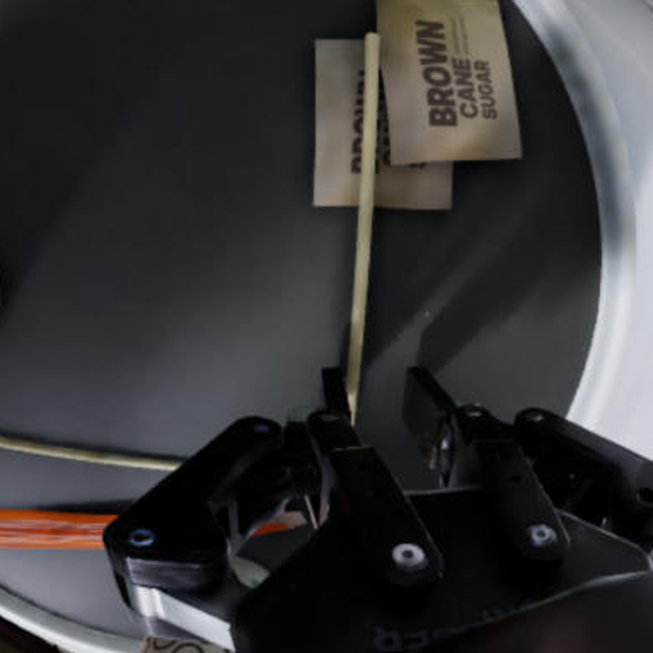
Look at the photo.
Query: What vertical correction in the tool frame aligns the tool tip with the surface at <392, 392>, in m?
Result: Down by 0.007 m.
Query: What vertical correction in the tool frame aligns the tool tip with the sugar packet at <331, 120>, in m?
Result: Up by 0.099 m.
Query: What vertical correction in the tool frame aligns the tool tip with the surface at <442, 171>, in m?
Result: Up by 0.082 m.
